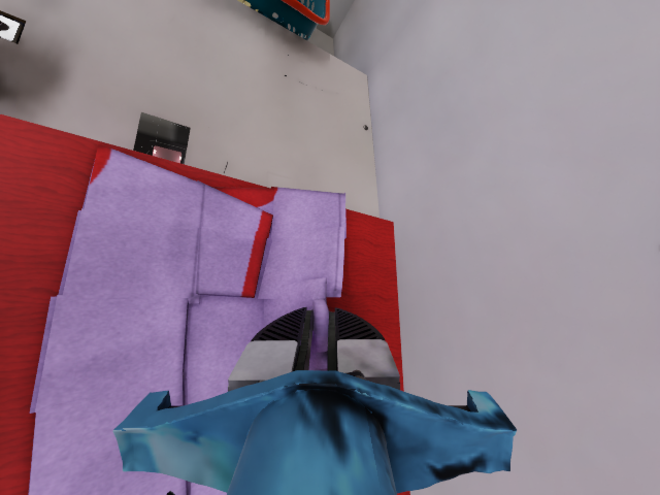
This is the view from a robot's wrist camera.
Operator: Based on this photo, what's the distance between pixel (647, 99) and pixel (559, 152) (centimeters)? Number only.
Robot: 6.9
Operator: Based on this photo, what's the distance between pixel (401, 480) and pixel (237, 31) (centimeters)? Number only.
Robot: 65.2
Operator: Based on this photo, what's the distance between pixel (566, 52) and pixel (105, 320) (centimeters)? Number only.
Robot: 54.7
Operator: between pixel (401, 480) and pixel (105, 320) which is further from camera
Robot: pixel (105, 320)
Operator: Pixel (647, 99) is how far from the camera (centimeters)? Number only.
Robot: 23.2
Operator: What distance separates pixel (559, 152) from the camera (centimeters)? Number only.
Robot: 28.5
